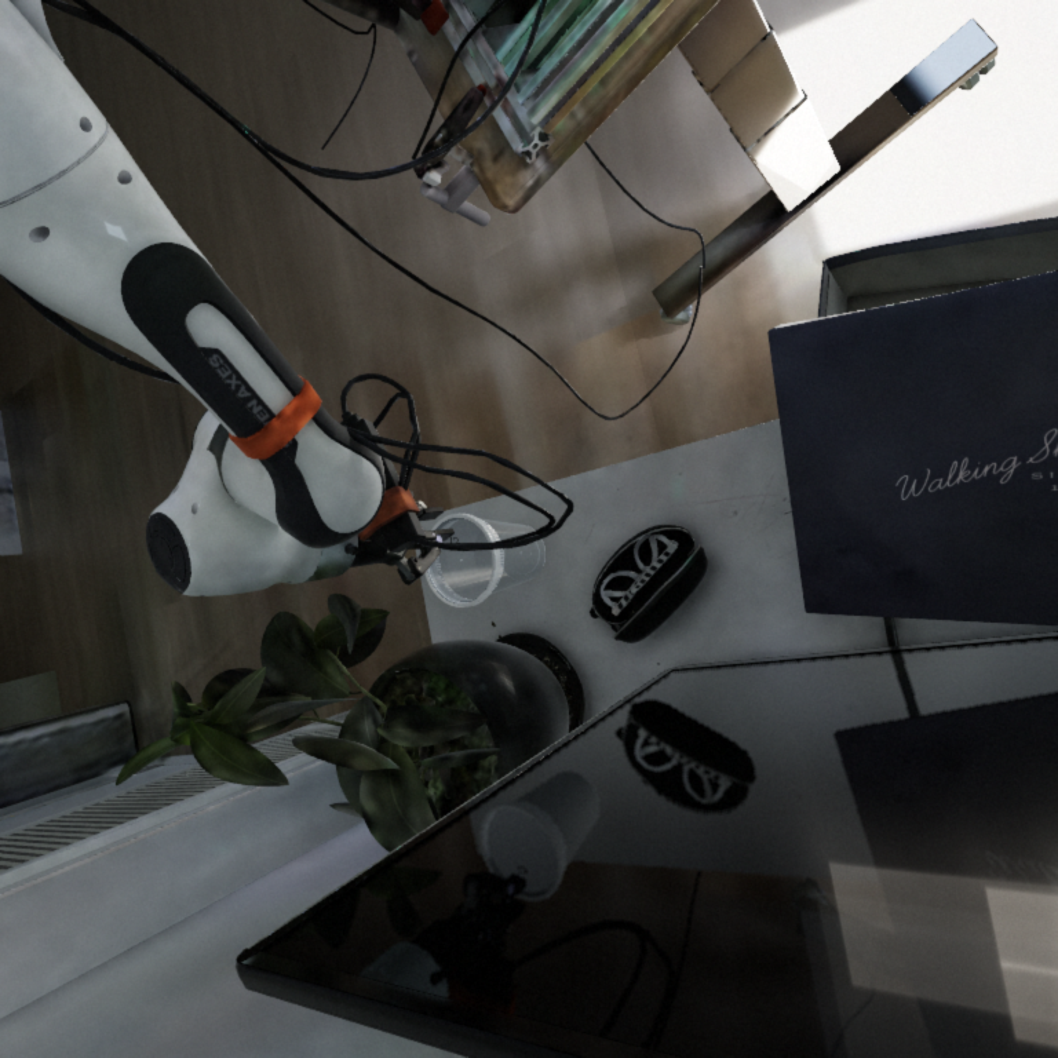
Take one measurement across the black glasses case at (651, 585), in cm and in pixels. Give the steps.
True span ≈ 9.9 cm
Opposite edges: (617, 551), (676, 610)
Span in the image = √((676 - 617)² + (610 - 551)²) = 83 px
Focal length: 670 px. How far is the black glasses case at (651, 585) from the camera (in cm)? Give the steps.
Depth = focal length × true span / span in the image = 670 × 9.9 / 83 = 79.9 cm
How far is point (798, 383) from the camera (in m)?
0.585
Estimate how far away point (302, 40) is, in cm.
205.0
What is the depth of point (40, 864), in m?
0.900
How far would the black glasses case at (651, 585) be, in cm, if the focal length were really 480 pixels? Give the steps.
Depth = focal length × true span / span in the image = 480 × 9.9 / 83 = 57.3 cm
